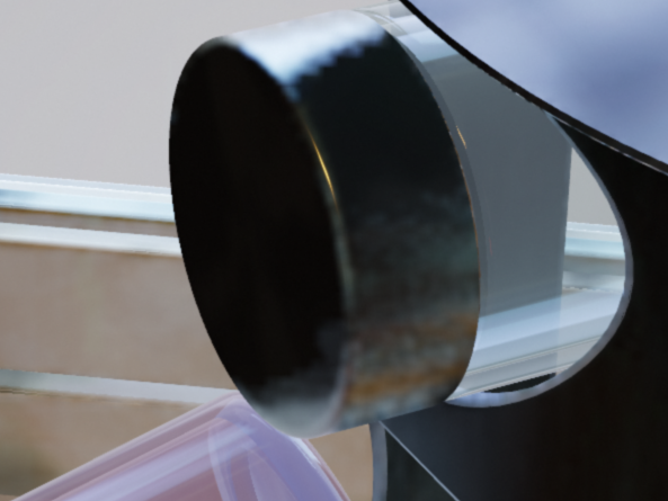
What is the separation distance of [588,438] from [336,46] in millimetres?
50

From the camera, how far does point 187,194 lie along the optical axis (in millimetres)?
455

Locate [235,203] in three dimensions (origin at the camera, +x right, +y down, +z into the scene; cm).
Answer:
(-1.0, -0.5, 44.3)

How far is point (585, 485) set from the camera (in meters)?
0.450

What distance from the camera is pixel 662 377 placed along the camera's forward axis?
44.1 centimetres

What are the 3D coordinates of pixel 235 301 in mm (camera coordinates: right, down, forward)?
(-10, 5, 449)

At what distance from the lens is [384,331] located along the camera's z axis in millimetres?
427

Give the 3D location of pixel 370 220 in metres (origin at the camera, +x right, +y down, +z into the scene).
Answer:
(0.004, -0.003, 0.424)

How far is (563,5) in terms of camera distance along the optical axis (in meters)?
0.397

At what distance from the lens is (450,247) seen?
428 mm

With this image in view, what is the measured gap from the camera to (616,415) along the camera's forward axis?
0.444 meters

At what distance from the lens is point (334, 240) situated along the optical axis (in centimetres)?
42.3

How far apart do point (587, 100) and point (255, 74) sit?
0.055 meters

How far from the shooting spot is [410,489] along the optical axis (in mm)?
513

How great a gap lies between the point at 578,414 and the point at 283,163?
0.043 meters
